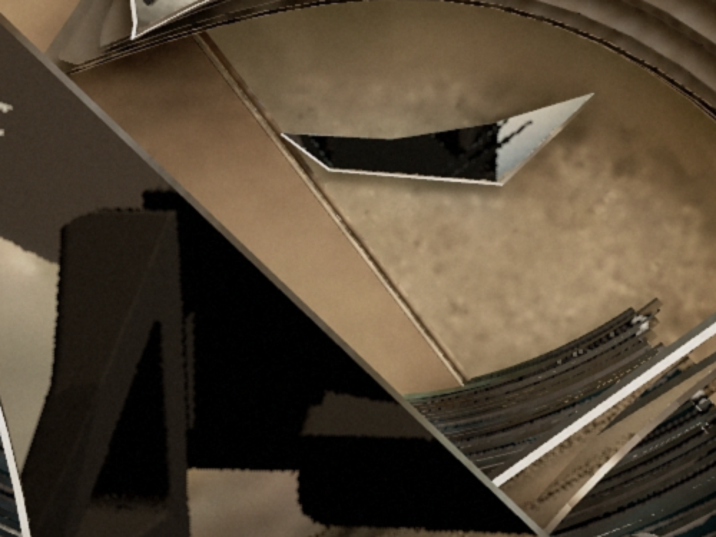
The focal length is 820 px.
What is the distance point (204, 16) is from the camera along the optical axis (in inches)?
8.79

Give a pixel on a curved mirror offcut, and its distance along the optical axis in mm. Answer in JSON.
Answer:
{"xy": [529, 470], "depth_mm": 123}

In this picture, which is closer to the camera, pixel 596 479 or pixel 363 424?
pixel 363 424

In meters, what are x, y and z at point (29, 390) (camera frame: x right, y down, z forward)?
(-0.034, 0.013, 0.086)

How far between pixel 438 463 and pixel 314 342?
18mm

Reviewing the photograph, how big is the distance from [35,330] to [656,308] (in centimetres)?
21.1

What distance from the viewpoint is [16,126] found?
0.259ft

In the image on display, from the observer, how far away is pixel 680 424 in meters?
0.198

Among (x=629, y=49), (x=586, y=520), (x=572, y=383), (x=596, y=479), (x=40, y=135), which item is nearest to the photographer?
(x=40, y=135)

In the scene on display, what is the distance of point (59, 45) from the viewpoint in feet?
0.757

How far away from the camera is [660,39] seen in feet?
0.712

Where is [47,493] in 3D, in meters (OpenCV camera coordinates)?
(-0.033, 0.024, 0.089)

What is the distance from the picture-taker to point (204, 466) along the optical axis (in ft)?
0.287

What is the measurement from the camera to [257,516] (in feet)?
0.291

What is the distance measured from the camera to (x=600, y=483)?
192 millimetres

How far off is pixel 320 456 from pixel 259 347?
0.013 m

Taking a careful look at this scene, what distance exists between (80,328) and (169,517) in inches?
0.89

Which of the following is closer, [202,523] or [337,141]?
[202,523]
